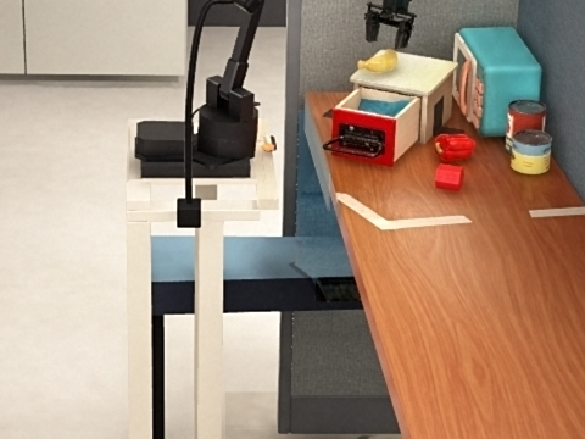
[INFO] estimated depth of the yellow banana at (374,64) (feet): 12
[INFO] closer: the white drawer cabinet at (422,92) or the spot at (62,193): white drawer cabinet at (422,92)
[INFO] the spot at (524,23) ↔ the red bell pepper at (452,144) distance (feet): 1
[INFO] depth of the red bell pepper at (452,144) (feet): 11
[INFO] the spot at (140,148) depth from viewpoint (feet): 11
[INFO] closer: the spot at (385,154) or the spot at (436,422): spot at (436,422)
